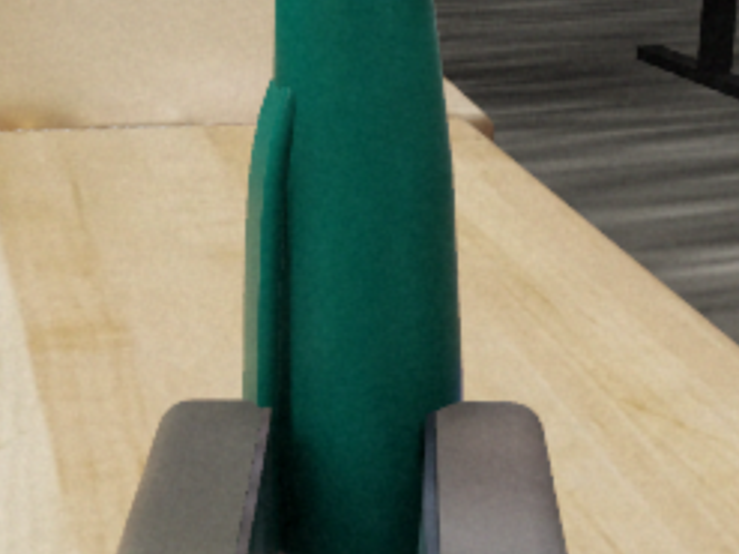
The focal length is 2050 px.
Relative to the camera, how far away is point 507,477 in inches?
4.25

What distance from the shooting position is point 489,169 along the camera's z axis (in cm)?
68.2

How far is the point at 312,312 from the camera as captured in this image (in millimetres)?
117

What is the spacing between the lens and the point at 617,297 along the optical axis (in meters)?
0.55

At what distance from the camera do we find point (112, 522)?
0.41 metres

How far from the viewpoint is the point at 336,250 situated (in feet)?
0.38

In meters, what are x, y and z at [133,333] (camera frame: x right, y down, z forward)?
(-0.059, 0.014, 0.516)

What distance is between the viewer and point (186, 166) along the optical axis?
2.219 feet

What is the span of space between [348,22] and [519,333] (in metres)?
0.41

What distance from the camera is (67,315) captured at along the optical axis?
0.53 metres

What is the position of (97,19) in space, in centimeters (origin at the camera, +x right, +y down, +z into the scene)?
(-12.1, -11.4, 92.1)

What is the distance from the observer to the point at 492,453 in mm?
112

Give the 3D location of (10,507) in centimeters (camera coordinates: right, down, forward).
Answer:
(-7.2, 4.6, 41.2)
